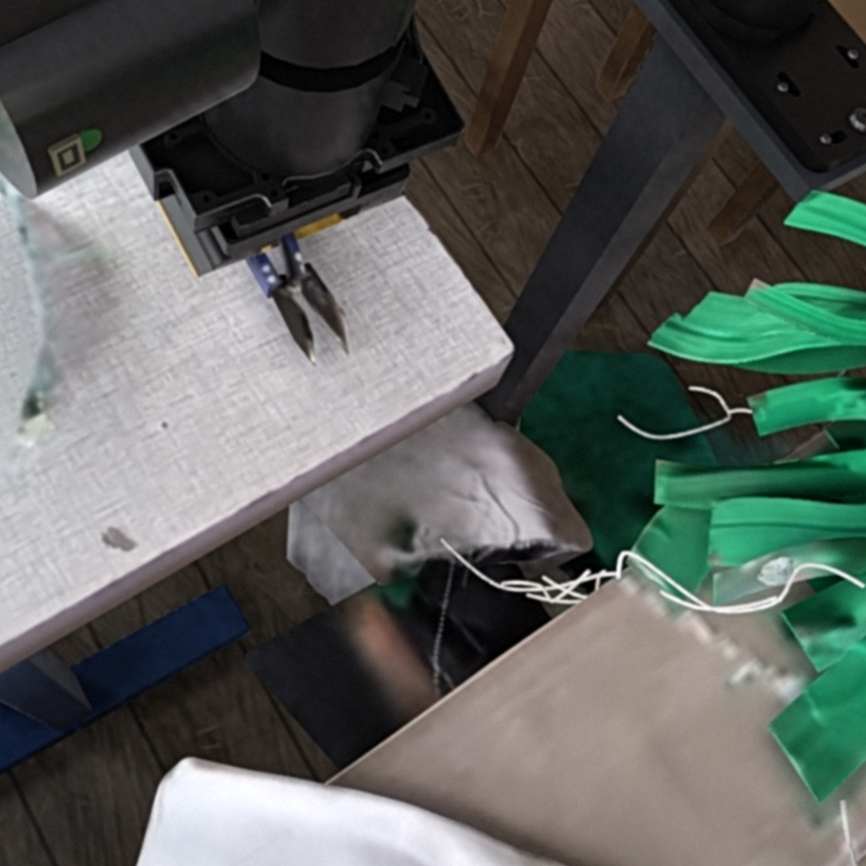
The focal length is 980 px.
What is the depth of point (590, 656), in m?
0.312
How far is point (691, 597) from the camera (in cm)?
31.6
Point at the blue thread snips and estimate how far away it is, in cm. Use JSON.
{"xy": [323, 299], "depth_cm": 39.3}
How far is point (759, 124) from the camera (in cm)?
46.9
